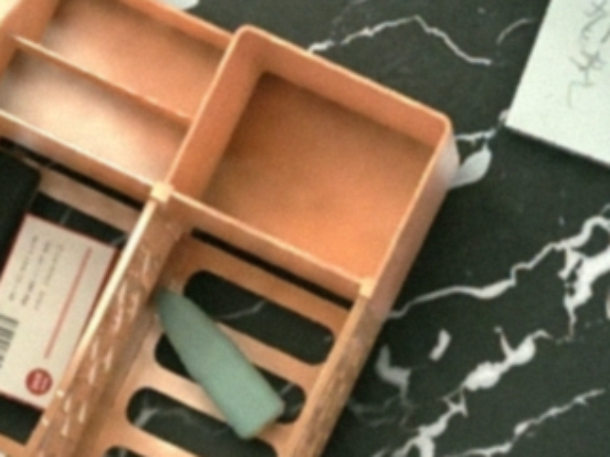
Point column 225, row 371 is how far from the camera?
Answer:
1.61 meters
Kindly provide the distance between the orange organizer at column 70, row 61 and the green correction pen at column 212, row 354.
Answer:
0.12 meters
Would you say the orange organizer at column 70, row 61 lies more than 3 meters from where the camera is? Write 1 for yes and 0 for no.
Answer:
0
